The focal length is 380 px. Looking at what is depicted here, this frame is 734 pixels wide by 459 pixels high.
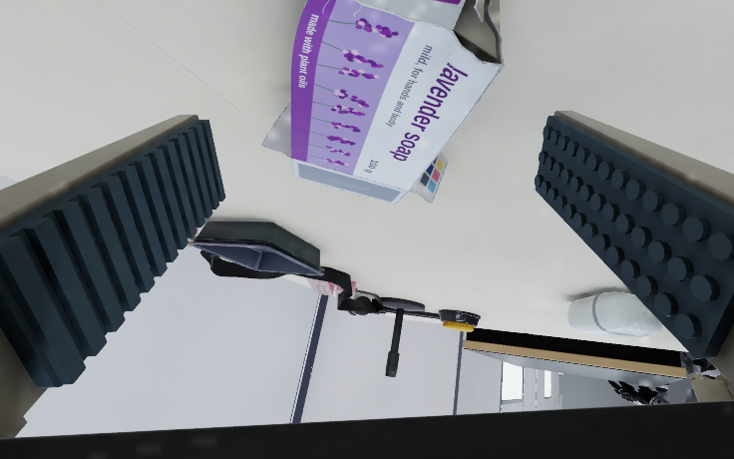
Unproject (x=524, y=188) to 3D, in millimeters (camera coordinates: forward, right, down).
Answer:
(229, 99, -27)

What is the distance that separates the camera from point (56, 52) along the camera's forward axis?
19.2 centimetres

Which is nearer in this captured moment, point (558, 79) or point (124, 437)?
point (124, 437)

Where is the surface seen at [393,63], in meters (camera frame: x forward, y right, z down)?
(0.099, 0.007, -0.045)

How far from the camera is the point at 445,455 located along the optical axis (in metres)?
0.019

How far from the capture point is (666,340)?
0.671 metres

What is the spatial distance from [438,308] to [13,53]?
2.329 feet

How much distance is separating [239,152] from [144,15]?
10.9 centimetres

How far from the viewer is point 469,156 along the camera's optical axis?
0.207 m

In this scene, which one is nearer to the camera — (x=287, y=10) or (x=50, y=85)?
(x=287, y=10)

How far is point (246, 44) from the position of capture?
0.520 feet

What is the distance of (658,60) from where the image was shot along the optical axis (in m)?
0.122

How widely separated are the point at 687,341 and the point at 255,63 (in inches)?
6.93

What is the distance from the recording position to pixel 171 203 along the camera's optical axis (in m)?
0.070

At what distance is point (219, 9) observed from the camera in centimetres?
14.4

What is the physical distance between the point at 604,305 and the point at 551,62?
364 millimetres

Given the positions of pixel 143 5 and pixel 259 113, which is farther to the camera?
pixel 259 113
